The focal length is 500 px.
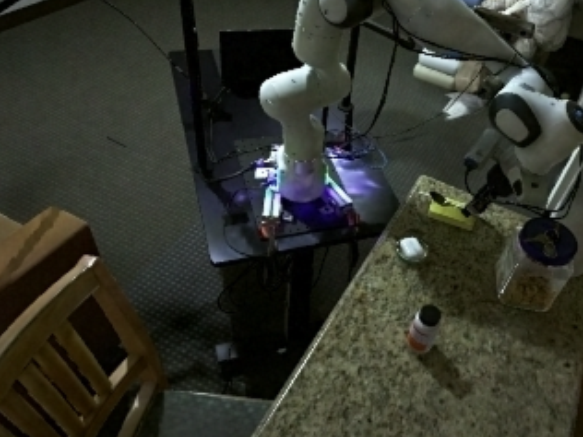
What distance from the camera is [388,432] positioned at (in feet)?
2.765

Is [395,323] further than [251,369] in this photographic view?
No

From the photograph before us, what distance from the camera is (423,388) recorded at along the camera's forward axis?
2.939 feet

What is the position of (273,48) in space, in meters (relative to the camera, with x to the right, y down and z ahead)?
(-0.049, -0.639, 1.894)

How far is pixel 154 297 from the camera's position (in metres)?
2.195

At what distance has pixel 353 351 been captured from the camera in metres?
0.949

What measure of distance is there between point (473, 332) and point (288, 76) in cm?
72.6

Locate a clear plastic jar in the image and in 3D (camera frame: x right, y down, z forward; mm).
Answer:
(524, 281), at (478, 128, 947)

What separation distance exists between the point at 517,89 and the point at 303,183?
69.8 cm

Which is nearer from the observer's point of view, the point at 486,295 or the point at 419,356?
the point at 419,356

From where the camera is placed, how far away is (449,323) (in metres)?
0.990

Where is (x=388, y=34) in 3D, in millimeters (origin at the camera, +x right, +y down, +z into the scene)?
(328, -610, 1596)

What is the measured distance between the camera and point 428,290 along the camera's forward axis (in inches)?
41.24

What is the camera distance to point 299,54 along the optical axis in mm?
1141

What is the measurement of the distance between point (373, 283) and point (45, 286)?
0.941 m

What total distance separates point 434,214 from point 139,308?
4.614ft

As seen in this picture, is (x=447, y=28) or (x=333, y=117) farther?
(x=333, y=117)

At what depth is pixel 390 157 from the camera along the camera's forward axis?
2888 millimetres
